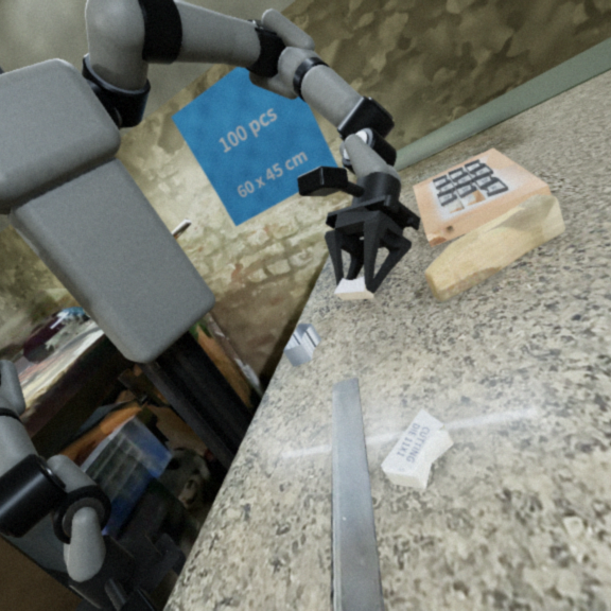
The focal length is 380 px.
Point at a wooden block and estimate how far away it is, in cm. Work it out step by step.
Pixel: (506, 231)
Edges: (482, 225), (506, 266)
Size in pixels = √((506 − 482)² + (266 − 225)²) = 48 px
Physical size ≈ 4.6 cm
Distance = focal length × physical size ÷ size in pixels = 380 × 4.6 ÷ 48 = 36.4 cm
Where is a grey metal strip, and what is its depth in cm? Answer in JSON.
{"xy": [353, 543], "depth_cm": 22.4}
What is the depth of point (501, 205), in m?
0.456
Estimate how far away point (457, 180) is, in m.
0.591
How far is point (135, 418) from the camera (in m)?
1.429
